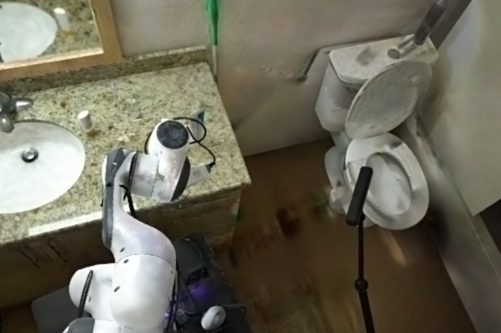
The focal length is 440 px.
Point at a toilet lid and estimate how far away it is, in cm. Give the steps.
Position in the image: (397, 83)
Edge pixels: (349, 136), (425, 60)
Apparent size = √((425 - 349)² + (136 - 60)²) = 107 px
Physical size ≈ 50.1 cm
Depth = focal length × physical size / apparent size = 440 × 50.1 / 107 = 206.0 cm
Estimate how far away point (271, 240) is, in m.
2.436
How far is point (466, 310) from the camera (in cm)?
241.8
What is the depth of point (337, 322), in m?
2.309
